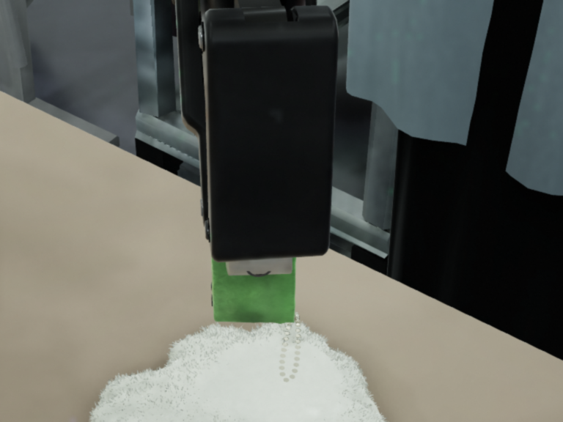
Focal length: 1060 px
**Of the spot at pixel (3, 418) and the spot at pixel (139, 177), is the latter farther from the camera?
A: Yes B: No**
A

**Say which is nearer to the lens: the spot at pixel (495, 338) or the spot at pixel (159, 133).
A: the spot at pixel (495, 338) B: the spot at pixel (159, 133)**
A

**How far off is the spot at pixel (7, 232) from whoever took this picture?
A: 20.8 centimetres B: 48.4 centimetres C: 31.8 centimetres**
B

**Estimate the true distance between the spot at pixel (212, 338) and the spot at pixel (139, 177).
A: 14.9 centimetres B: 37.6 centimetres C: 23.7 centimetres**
A

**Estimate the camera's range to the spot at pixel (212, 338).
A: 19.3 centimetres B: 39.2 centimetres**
B

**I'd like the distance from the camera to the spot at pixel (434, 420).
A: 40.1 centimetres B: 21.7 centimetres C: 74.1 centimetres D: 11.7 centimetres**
A

